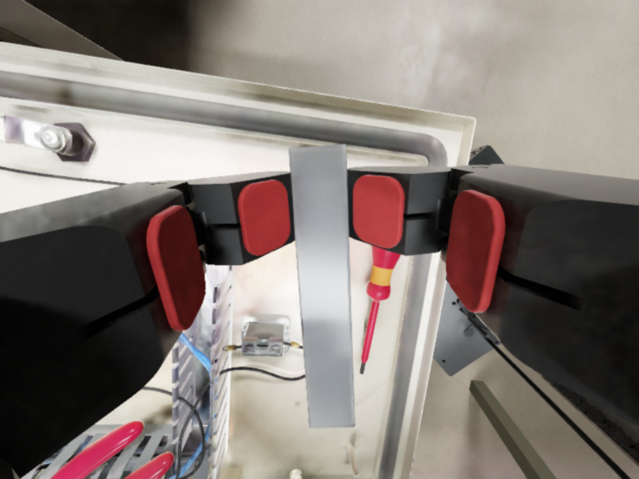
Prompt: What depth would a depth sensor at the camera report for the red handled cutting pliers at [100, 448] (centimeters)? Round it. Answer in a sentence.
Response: The z-distance from the camera to the red handled cutting pliers at [100, 448] is 17 centimetres.

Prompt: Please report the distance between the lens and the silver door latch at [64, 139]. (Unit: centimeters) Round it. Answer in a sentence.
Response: In this image, the depth of the silver door latch at [64, 139] is roughly 17 centimetres.

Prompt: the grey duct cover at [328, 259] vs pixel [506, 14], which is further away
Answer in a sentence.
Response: Of the grey duct cover at [328, 259] and pixel [506, 14], the more remote from the camera is pixel [506, 14].

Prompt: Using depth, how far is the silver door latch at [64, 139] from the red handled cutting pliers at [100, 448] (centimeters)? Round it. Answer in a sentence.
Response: Taking depth into account, the silver door latch at [64, 139] and the red handled cutting pliers at [100, 448] are 20 centimetres apart.

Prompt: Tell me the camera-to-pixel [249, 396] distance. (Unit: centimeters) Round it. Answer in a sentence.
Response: Along the camera's viewing axis, pixel [249, 396] is 24 centimetres out.

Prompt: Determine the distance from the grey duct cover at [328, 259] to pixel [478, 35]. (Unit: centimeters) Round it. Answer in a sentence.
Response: Taking depth into account, the grey duct cover at [328, 259] and pixel [478, 35] are 133 centimetres apart.

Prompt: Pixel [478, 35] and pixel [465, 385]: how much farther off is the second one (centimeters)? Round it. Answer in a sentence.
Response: With pixel [478, 35] set to zero depth, pixel [465, 385] sits at 28 centimetres.

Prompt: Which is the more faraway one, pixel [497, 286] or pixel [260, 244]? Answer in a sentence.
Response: Depth comparison of pixel [497, 286] and pixel [260, 244]: the farther is pixel [260, 244].

